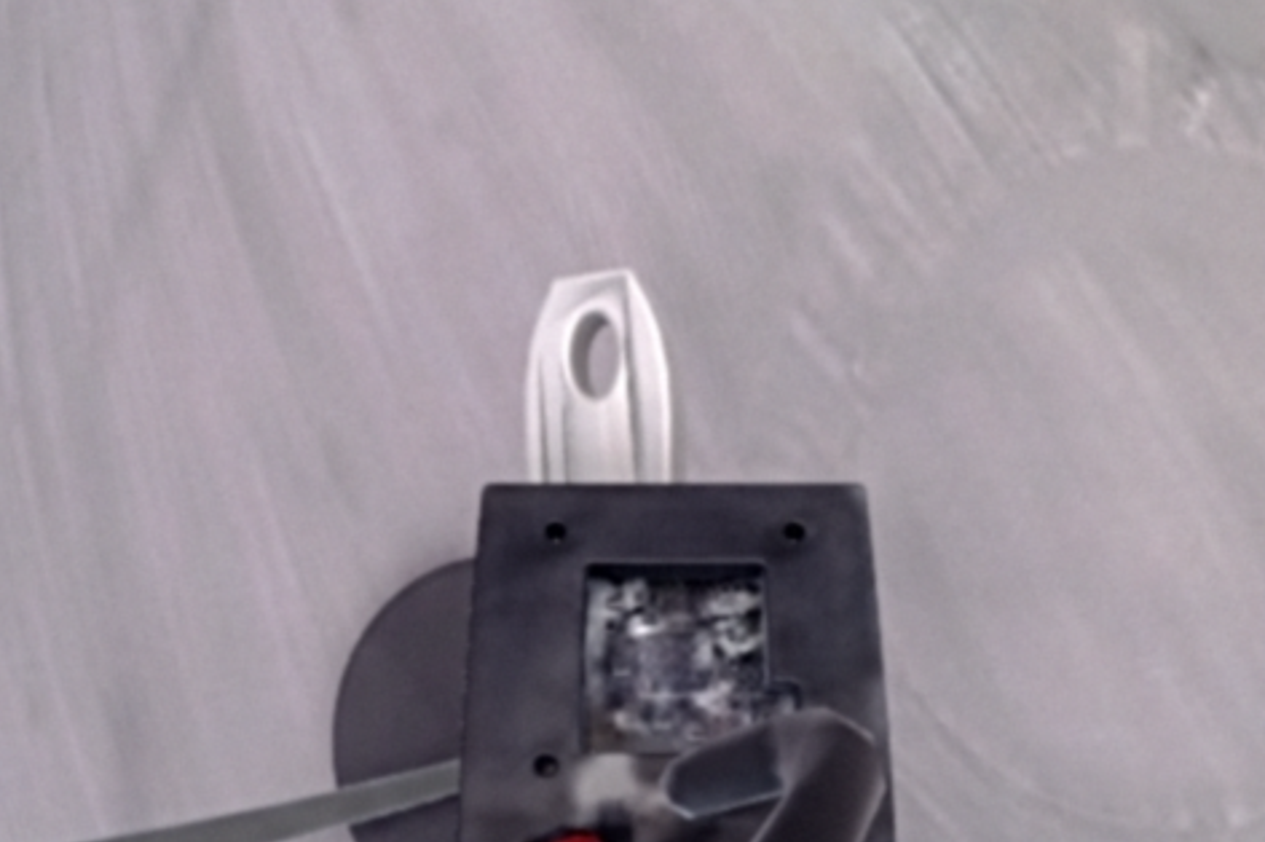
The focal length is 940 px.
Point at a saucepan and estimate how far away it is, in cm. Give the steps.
Location: (561, 422)
Opposite edges: (525, 375), (680, 375)
Apparent span = 680 - 525 = 155 px
Real span ~ 2.6 cm
Distance from the camera = focal length * real span / apparent span = 940 * 2.6 / 155 = 15.8 cm
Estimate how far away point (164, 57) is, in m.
0.372
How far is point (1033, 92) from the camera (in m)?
0.243
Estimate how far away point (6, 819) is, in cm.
34.9
